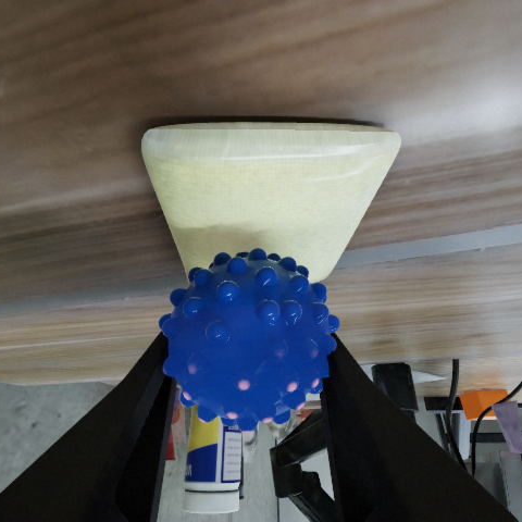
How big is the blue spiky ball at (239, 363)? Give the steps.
True span ≈ 6.1 cm
Opposite edges: (225, 426), (266, 254)
Span in pixels = √((266 − 225)² + (426 − 254)²) = 177 px
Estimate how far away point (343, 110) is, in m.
0.112
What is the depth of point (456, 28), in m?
0.091
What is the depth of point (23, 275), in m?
0.212
